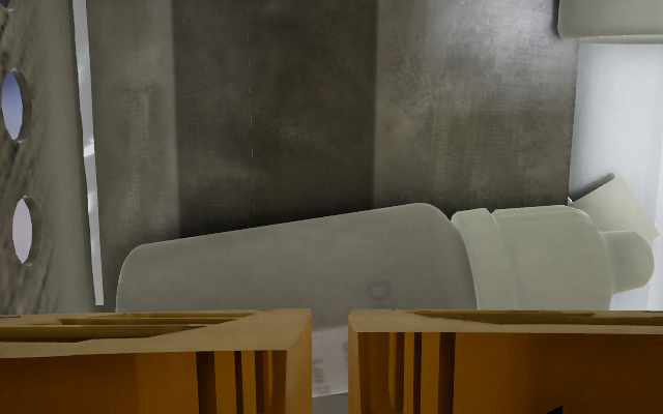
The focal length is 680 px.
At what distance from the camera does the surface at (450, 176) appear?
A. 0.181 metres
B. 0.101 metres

B. 0.101 metres

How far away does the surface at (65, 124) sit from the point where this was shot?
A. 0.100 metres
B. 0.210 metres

A. 0.100 metres

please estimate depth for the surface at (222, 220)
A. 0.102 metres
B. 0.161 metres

A. 0.102 metres

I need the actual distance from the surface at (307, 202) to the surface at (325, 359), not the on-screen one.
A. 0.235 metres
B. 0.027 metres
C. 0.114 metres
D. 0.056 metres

B. 0.027 metres

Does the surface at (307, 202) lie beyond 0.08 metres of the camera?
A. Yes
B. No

A. Yes

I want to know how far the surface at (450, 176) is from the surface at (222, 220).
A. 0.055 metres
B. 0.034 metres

B. 0.034 metres

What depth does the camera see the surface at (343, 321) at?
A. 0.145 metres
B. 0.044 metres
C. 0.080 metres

C. 0.080 metres

